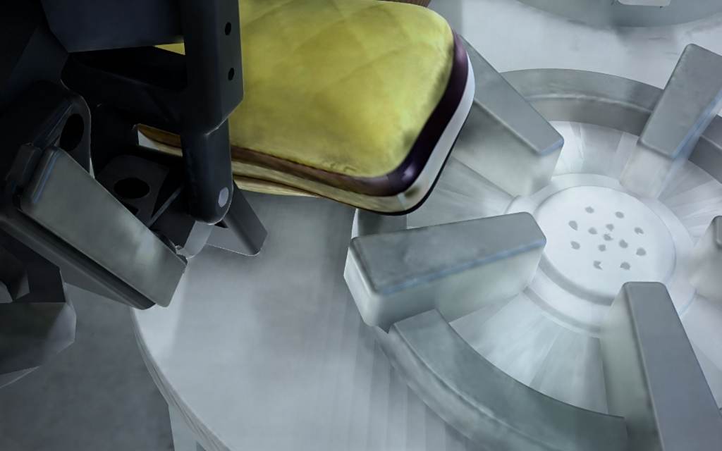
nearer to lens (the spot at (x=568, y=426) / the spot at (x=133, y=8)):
The spot at (x=133, y=8)
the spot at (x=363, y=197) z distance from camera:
0.215 m
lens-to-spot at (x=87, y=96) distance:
0.178 m
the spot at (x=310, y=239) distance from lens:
0.247 m
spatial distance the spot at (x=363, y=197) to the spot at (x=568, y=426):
0.069 m
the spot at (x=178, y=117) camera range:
0.172 m
